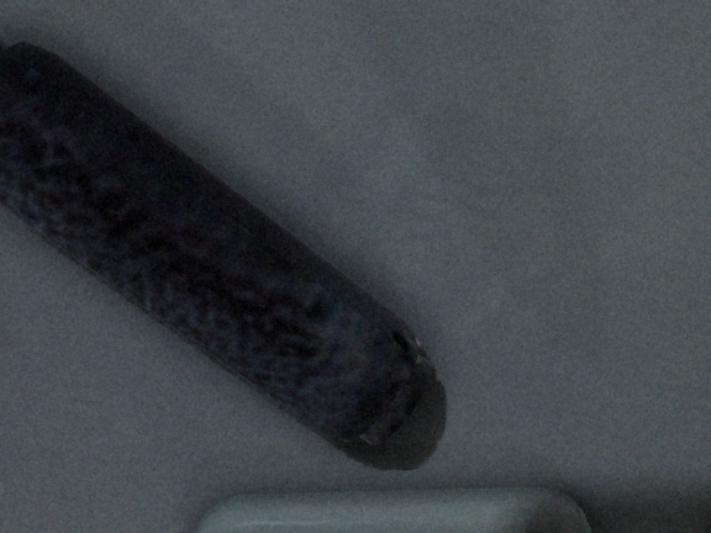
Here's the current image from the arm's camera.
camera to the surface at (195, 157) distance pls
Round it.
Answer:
about 4 in
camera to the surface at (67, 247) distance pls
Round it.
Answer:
about 4 in
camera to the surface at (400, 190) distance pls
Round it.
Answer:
about 4 in
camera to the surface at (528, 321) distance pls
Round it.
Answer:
about 4 in
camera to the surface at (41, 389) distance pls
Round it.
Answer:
about 4 in
